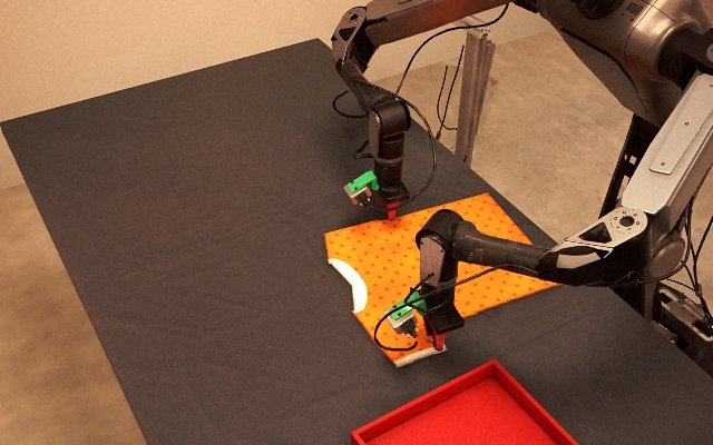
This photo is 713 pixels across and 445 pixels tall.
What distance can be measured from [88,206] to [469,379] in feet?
3.010

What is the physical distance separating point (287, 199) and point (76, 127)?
1.992 feet

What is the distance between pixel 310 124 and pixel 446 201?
17.22 inches

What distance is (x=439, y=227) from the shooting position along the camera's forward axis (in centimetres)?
127.7

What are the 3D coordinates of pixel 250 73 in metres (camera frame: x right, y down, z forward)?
(-0.286, -0.400, 2.245)

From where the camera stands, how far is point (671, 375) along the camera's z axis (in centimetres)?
144.3

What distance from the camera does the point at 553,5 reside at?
150.9 cm

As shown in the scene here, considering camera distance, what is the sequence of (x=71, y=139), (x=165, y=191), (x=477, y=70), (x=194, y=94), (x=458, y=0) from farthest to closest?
1. (x=477, y=70)
2. (x=194, y=94)
3. (x=71, y=139)
4. (x=165, y=191)
5. (x=458, y=0)

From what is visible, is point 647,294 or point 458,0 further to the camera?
point 647,294

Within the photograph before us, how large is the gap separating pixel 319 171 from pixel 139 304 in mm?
533

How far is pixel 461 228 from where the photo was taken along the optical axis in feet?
4.141

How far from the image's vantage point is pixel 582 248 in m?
1.170

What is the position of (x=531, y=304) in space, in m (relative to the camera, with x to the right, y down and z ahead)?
(0.331, 0.154, 1.576)

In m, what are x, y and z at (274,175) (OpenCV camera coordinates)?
(-0.185, -0.107, 1.891)

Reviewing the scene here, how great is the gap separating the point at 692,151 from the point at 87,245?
1156 mm

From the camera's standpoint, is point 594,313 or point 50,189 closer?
point 594,313

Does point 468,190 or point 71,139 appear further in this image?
point 71,139

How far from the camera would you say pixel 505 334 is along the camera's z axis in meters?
1.516

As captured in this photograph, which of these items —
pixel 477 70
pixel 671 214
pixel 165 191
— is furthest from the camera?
pixel 477 70

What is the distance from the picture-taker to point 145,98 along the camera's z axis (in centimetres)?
214.6

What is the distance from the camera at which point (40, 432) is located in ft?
7.929

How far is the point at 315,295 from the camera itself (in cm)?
159.3

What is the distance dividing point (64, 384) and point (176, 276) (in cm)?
113.7
